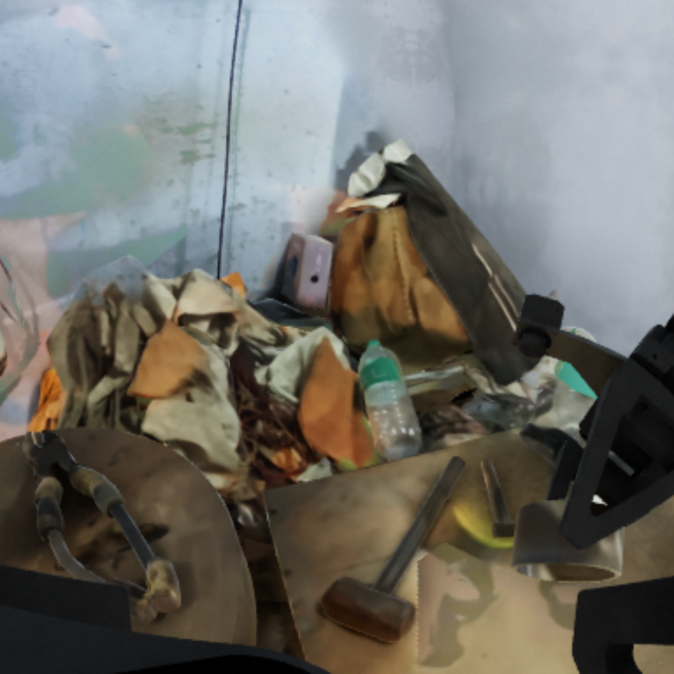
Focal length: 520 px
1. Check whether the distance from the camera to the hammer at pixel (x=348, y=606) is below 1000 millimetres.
Yes.
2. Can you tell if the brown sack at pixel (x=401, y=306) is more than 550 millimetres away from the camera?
Yes.
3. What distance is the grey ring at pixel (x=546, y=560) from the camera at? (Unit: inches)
7.7 inches.
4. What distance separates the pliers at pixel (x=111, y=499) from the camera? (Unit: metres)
0.294 metres.
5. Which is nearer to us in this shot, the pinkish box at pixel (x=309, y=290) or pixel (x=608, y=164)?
The pinkish box at pixel (x=309, y=290).
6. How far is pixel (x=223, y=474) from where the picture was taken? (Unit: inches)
28.2 inches.
